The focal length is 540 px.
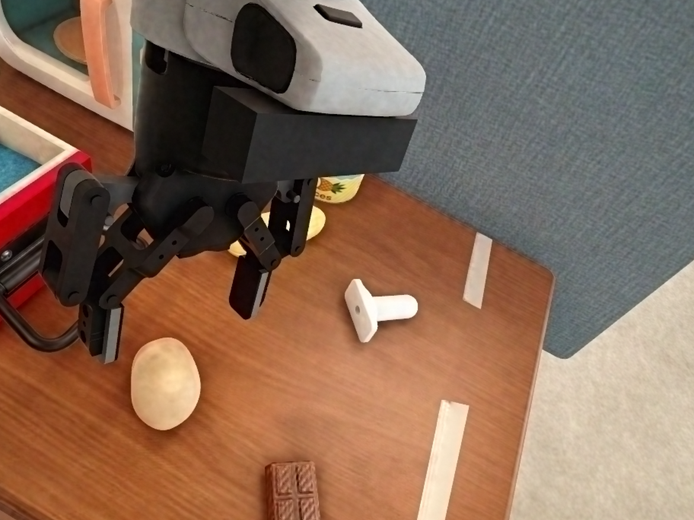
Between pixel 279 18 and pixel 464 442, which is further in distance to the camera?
pixel 464 442

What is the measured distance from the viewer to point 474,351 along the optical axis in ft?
1.469

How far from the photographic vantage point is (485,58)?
43.2 centimetres

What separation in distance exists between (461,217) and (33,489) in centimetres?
41.8

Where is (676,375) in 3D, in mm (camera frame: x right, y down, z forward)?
(871, 306, 1432)

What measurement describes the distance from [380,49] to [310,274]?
0.886 feet

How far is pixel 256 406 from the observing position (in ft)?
1.200

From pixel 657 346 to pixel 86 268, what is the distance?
5.220 feet

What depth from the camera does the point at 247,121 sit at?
0.570ft

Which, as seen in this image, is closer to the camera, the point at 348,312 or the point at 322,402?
the point at 322,402

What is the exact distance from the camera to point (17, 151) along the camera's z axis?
14.55 inches

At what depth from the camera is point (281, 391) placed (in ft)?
1.240

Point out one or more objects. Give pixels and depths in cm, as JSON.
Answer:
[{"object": "brown chocolate bar", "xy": [284, 513], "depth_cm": 31.7}, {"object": "potato", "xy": [153, 385], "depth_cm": 31.2}]

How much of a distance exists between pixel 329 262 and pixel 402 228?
9.2 cm

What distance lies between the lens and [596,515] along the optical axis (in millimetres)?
1121

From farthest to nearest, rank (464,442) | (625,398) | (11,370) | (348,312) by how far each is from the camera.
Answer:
(625,398)
(348,312)
(464,442)
(11,370)

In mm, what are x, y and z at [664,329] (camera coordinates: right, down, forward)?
(898, 197, 1531)

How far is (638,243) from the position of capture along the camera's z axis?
486 millimetres
